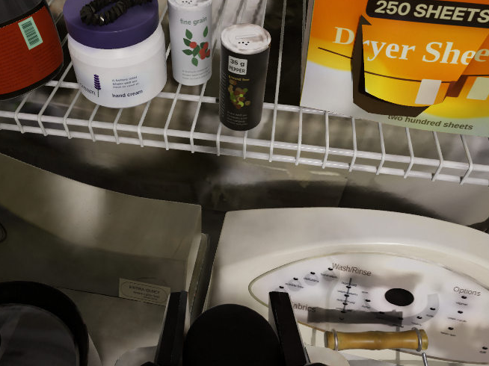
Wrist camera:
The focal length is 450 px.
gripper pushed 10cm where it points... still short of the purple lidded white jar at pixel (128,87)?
Yep
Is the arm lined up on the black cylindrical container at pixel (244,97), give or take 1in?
Nope
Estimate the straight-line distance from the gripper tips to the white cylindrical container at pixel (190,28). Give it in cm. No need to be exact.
31cm
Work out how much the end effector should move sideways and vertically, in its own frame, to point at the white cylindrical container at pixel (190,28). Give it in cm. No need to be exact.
Left 3cm and up 10cm
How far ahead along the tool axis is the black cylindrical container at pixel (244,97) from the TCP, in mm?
245mm
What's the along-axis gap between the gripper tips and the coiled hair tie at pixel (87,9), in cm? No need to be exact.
26cm
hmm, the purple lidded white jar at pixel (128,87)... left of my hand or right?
Left
